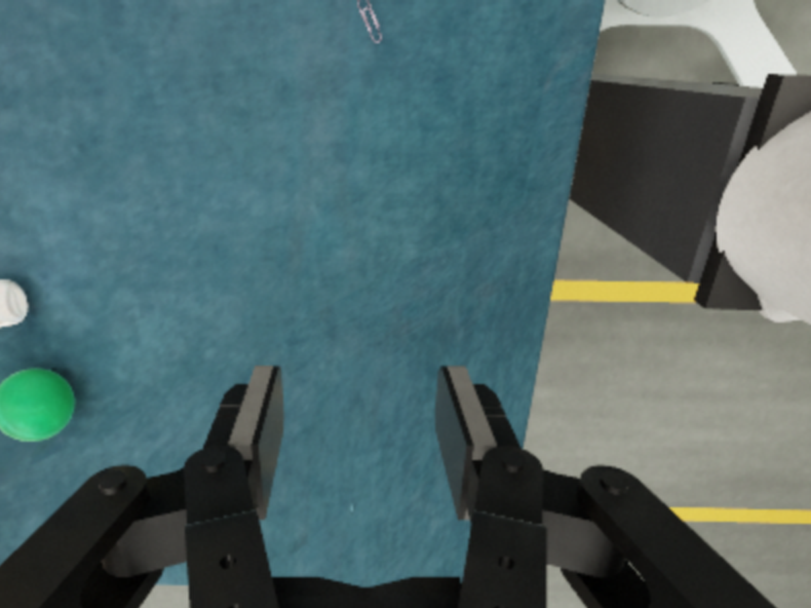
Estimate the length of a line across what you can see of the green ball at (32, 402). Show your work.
Physical size ≈ 6.1 cm
Endpoints: (32, 368), (32, 441)
Size in the image = 441 - 368 = 73 px
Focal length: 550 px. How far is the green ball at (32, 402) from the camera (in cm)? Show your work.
Distance = focal length × physical size / size in the image = 550 × 6.1 / 73 = 46.0 cm
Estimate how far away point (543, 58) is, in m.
0.38
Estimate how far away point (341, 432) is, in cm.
52.3
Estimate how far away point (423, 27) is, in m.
0.37
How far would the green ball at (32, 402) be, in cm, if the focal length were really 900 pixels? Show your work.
Distance = focal length × physical size / size in the image = 900 × 6.1 / 73 = 75.2 cm
